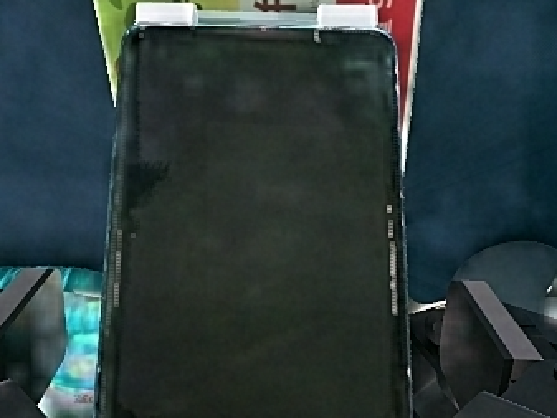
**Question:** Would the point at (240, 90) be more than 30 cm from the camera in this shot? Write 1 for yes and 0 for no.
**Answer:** 0

